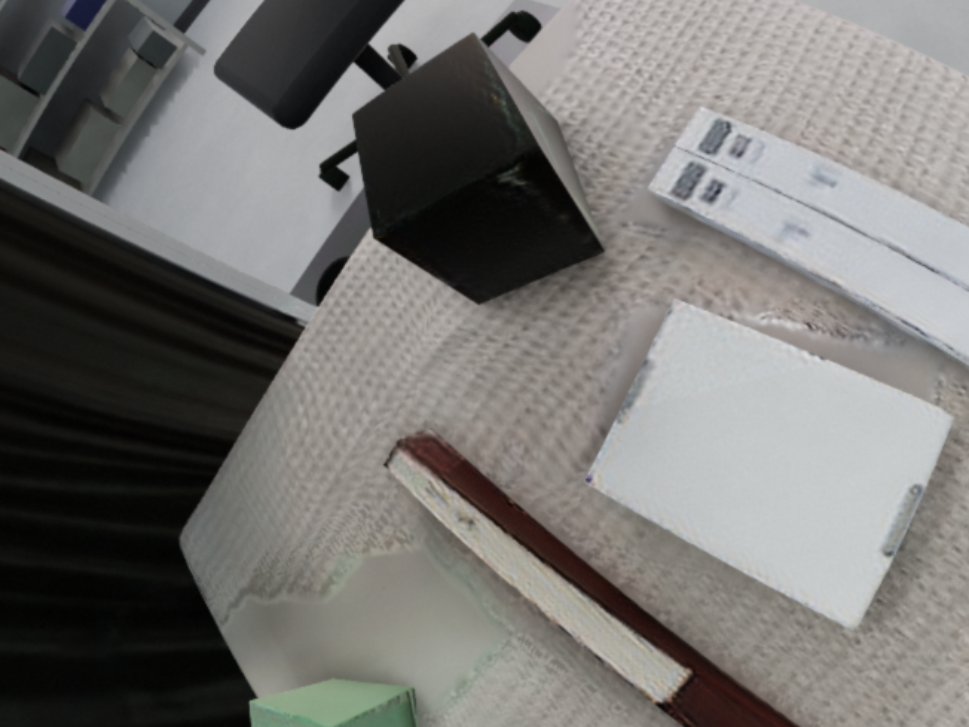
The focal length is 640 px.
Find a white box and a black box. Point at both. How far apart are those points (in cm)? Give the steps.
White box: pixel (760, 418), depth ~ 24.9 cm
Black box: pixel (452, 165), depth ~ 27.6 cm
Offset in the image plane ~ 17.0 cm
Depth offset = 27.6 - 24.9 = 2.7 cm
Straight-line distance = sqrt(offset in the image plane**2 + depth offset**2) = sqrt(17.0**2 + 2.7**2) = 17.2 cm
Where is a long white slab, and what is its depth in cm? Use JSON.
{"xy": [937, 254], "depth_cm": 25.5}
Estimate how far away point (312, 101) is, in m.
1.01
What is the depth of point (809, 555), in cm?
22.2
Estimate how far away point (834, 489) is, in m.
0.23
